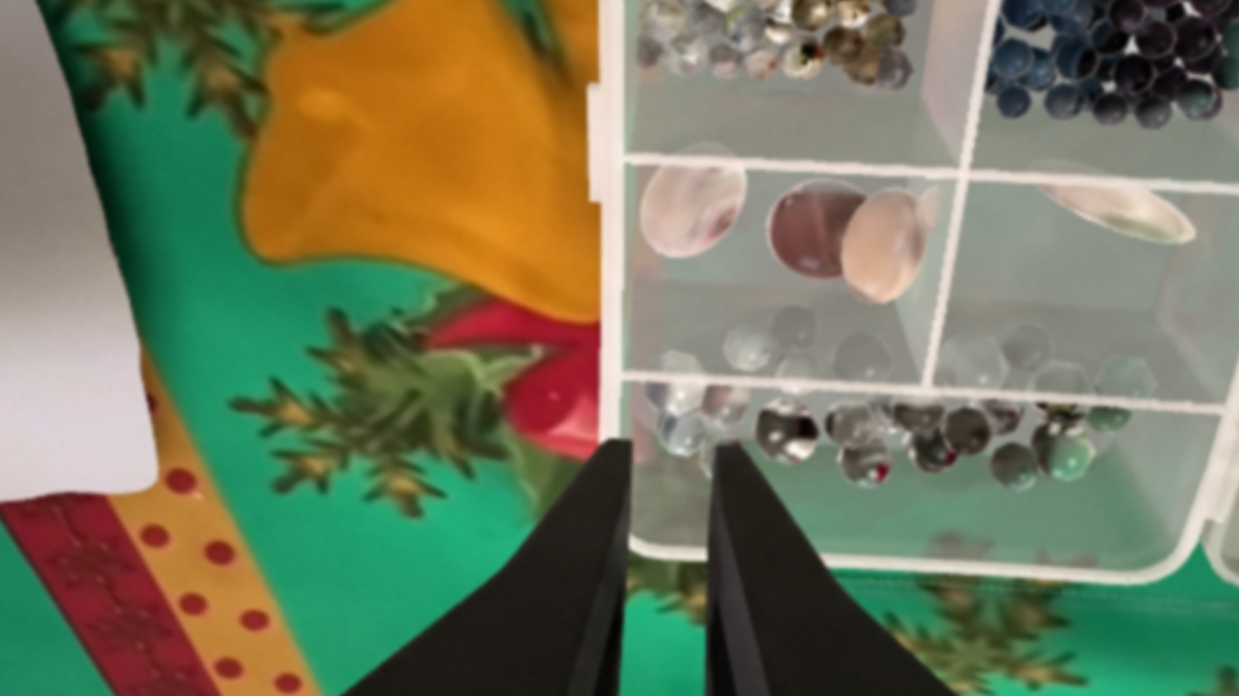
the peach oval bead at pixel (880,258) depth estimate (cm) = 14.5
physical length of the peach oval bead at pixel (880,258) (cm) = 1.7
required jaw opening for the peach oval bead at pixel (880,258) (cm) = 1.1
